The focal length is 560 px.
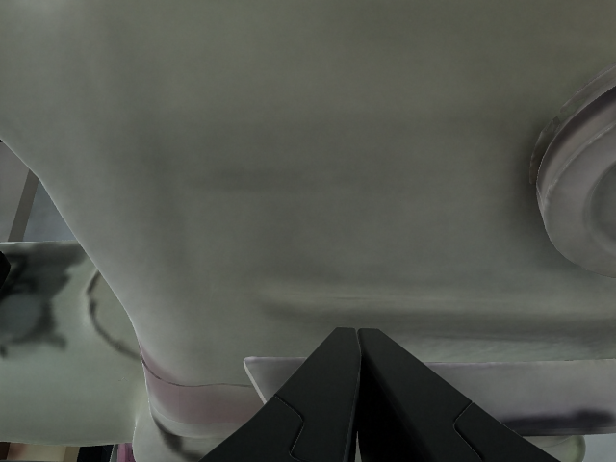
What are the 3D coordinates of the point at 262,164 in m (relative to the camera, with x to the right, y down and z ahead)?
(-0.008, -0.012, 0.098)

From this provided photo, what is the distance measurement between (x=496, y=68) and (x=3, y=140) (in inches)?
3.44

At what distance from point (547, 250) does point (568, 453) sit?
0.10 m

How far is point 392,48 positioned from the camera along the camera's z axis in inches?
3.22

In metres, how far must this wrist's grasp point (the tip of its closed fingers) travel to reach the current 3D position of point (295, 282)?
0.02

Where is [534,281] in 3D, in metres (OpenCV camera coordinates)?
(0.047, 0.011, 0.117)

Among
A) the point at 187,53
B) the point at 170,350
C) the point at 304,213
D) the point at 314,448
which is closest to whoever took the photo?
the point at 314,448

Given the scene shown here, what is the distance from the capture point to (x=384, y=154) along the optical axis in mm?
95

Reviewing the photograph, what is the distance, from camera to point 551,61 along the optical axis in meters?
0.08

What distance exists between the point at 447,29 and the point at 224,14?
0.104 ft

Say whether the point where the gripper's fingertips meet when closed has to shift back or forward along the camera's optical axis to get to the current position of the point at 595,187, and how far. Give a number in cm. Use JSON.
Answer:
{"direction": "back", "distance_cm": 2.4}

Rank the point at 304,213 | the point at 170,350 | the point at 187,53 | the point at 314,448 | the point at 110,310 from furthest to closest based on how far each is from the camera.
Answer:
the point at 110,310 → the point at 170,350 → the point at 304,213 → the point at 187,53 → the point at 314,448

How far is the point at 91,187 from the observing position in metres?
0.11

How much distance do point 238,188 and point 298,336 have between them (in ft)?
0.16

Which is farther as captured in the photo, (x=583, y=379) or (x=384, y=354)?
(x=583, y=379)

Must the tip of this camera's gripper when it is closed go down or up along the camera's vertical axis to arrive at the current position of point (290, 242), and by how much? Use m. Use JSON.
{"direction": "up", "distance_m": 0.022}

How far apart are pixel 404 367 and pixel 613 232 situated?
0.143ft

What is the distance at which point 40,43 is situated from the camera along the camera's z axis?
87 millimetres

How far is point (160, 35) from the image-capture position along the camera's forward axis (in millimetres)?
83

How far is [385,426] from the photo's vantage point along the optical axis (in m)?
0.08

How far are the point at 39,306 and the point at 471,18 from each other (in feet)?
0.65

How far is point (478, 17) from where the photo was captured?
0.08 m

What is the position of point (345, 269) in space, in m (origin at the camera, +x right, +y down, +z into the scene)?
(0.008, 0.008, 0.118)

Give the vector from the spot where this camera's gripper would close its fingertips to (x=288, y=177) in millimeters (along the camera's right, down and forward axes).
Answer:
(-12, -34, -9)

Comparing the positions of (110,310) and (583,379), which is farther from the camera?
(110,310)

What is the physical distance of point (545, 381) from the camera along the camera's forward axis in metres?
0.11

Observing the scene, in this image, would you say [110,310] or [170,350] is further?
[110,310]
